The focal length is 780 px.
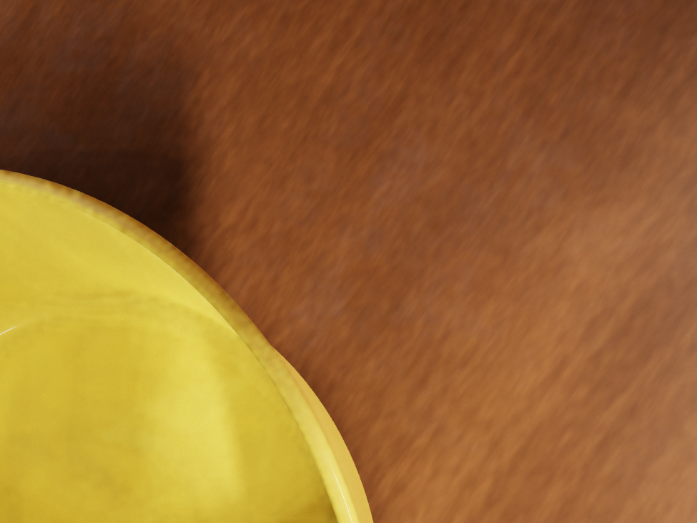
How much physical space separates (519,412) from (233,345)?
49 millimetres

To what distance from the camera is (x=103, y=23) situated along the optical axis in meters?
0.164

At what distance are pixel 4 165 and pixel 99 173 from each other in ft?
0.074

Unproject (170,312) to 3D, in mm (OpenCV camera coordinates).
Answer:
(-30, 9, 133)

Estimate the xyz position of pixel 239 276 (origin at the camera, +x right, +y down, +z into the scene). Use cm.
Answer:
(-2.0, 0.3, 14.7)

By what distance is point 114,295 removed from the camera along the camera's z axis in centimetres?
13.5

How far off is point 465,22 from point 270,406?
0.077 m

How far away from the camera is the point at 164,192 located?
0.154 meters

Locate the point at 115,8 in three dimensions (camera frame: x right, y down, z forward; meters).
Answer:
(-0.048, -0.053, 0.163)

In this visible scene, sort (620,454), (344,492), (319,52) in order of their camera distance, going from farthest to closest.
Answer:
1. (319,52)
2. (620,454)
3. (344,492)

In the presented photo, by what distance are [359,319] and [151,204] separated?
0.048m

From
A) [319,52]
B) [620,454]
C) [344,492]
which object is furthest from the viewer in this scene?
[319,52]

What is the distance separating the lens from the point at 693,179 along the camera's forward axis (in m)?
0.128

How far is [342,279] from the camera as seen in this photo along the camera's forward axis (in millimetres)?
142

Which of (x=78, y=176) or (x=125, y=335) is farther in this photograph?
(x=78, y=176)

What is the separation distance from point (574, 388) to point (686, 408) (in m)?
0.017

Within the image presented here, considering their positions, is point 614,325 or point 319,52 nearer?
point 614,325

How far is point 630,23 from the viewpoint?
0.135 meters

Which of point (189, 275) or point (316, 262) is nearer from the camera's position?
point (189, 275)

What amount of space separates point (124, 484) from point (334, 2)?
0.313ft

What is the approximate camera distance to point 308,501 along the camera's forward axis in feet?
0.407

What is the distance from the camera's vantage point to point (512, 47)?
0.458 feet

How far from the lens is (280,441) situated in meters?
0.126
